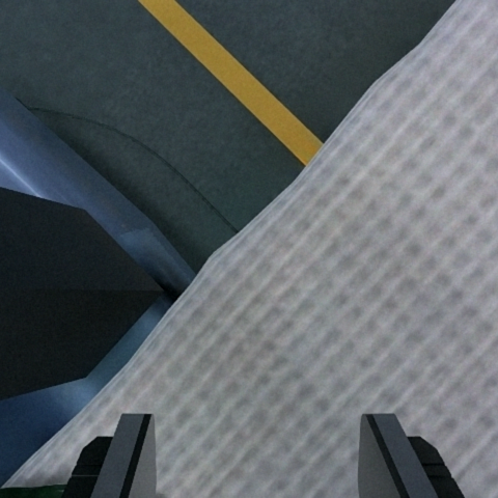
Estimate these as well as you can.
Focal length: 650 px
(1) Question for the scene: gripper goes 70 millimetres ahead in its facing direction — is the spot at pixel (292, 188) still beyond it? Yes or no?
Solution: yes
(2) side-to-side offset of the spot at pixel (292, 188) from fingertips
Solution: 19 millimetres to the right
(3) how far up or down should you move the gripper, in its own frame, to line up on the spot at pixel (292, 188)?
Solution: 38 millimetres up
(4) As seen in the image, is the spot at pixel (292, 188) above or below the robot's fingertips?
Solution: above
